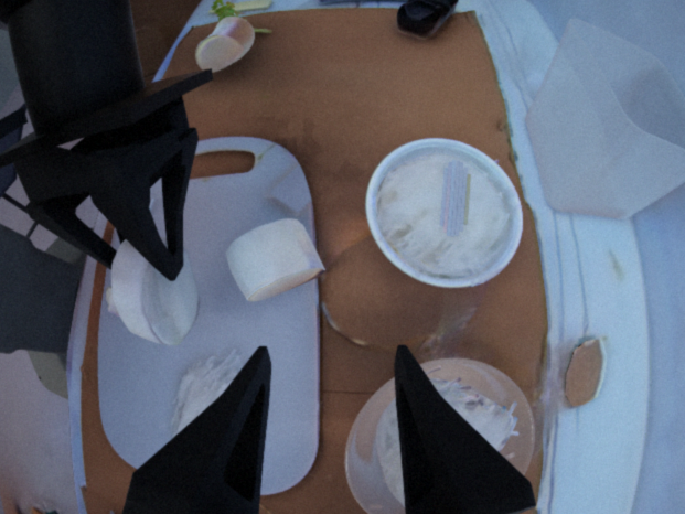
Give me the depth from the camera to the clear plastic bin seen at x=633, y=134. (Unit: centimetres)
I'd say 13.7 centimetres.
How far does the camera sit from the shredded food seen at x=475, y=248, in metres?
0.203 metres or so.
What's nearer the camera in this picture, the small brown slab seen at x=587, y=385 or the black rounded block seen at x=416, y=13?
The small brown slab is the nearer one.
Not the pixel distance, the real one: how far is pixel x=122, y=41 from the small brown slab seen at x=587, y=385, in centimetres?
I'd say 37.4 centimetres.
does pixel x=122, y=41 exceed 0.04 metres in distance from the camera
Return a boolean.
true
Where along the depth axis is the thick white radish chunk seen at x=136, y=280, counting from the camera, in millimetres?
Maybe 136 millimetres.
